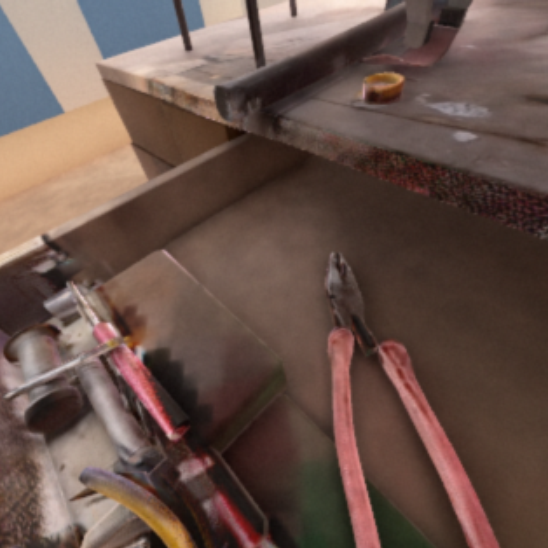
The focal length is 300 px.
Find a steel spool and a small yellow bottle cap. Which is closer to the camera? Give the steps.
Steel spool: pixel (42, 348), depth: about 21.6 cm
Small yellow bottle cap: pixel (381, 89), depth: about 23.8 cm
Comparison: 21.6 < 23.8
Closer: steel spool
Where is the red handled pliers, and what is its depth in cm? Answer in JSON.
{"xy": [351, 309], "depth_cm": 22.1}
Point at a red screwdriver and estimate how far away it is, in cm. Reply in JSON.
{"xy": [178, 421], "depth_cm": 15.5}
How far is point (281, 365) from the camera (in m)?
0.184
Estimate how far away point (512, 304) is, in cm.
22.4
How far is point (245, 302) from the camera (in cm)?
25.7
